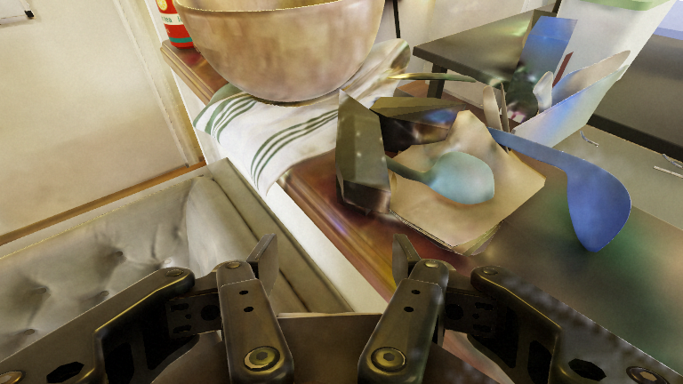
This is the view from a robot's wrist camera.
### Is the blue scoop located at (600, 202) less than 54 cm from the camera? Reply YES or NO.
YES.

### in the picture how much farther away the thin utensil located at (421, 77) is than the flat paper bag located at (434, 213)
Looks like 12.8 cm.

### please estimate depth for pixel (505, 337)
Roughly 10.7 cm.

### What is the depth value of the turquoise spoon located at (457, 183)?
Close to 30.8 cm.

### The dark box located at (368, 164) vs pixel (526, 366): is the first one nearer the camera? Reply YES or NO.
NO.

